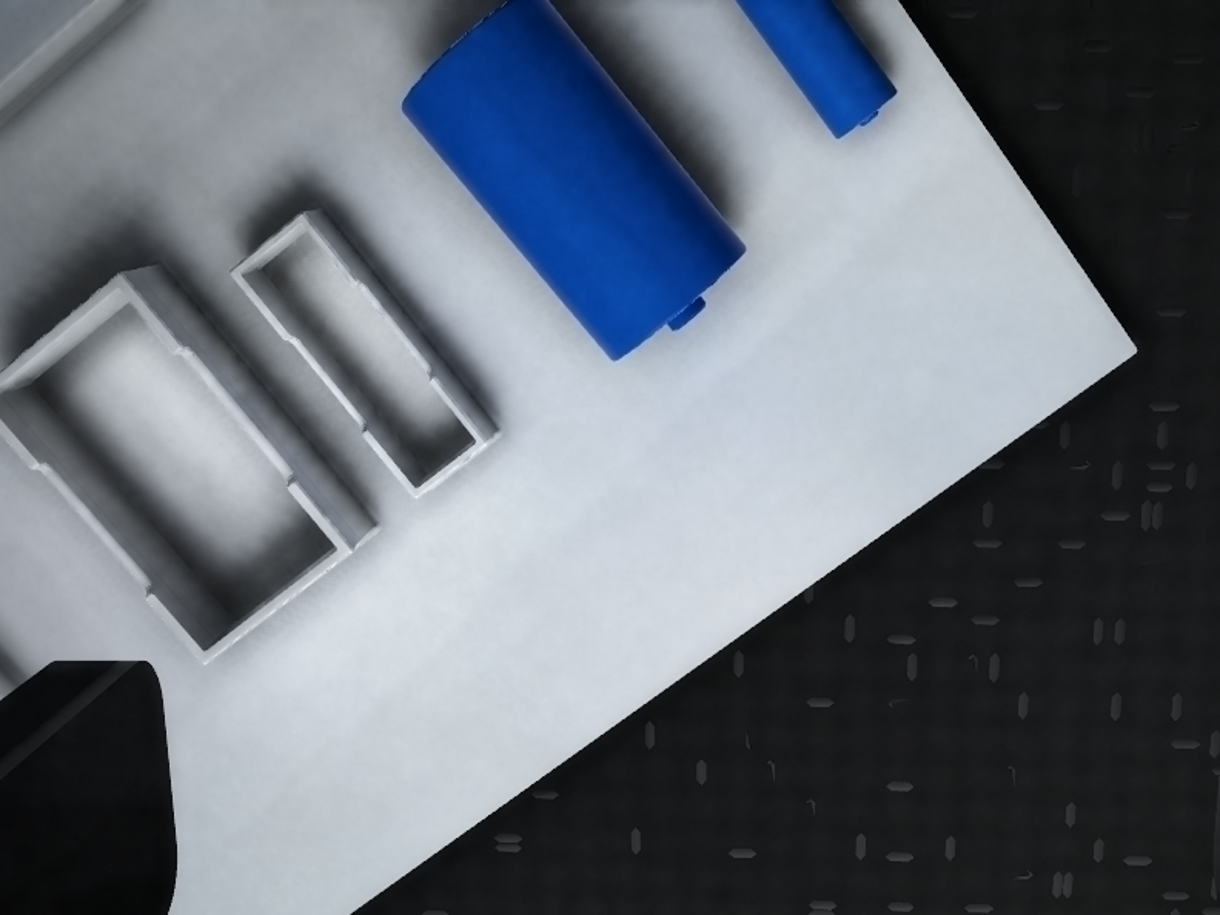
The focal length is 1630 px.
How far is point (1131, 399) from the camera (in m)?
0.33
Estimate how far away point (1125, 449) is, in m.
0.33
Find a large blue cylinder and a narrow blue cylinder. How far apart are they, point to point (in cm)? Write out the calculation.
Large blue cylinder: pixel (563, 202), depth ≈ 28.0 cm
Narrow blue cylinder: pixel (795, 40), depth ≈ 29.0 cm
Gap in the image plane ≈ 5.1 cm
Depth gap = 29.0 - 28.0 = 1.0 cm
Distance = sqrt(gap in the image plane^2 + depth gap^2) = sqrt(5.1^2 + 1.0^2) = 5.2 cm
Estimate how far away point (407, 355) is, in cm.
32.0
